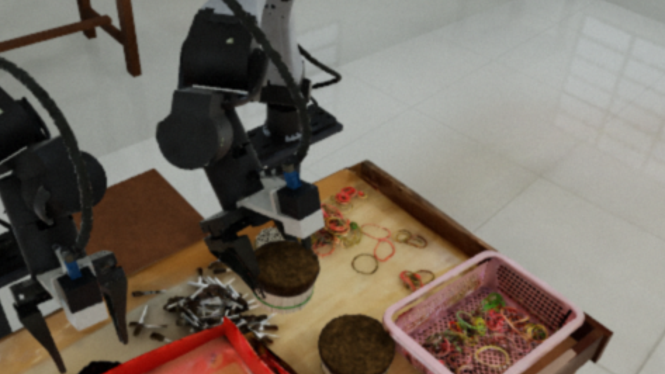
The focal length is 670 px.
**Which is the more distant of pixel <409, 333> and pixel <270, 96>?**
Pixel <270, 96>

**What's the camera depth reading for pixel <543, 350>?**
Roughly 30.9 in

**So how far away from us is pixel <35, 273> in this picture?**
Roughly 26.3 in

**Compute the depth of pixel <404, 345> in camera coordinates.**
Roughly 30.6 in

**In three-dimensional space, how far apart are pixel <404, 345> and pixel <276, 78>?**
Roughly 18.8 in

